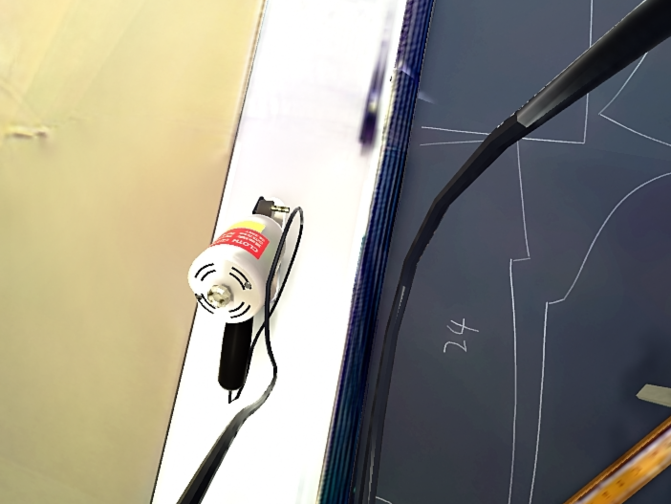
1. Is the black power cord at 655,25 located more distant from the camera compared to the white electric fabric cutter at 239,295? Yes or no?
no
2. Range to the spot at 38,281?
45 cm
3. What's the depth to the spot at 116,436?
46 cm
4. Estimate the distance from the camera to the spot at 98,304.
46 cm
5. What's the distance to the spot at 614,177 from the camera position?
49 cm
